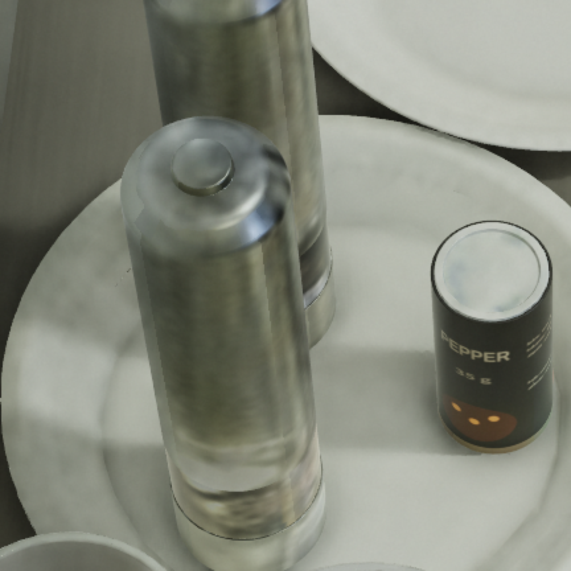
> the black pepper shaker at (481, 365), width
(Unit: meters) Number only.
0.04
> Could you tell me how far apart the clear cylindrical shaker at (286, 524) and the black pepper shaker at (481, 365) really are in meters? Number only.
0.08
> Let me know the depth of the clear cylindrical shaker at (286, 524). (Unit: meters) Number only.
1.30
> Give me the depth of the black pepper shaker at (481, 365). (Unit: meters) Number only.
1.30
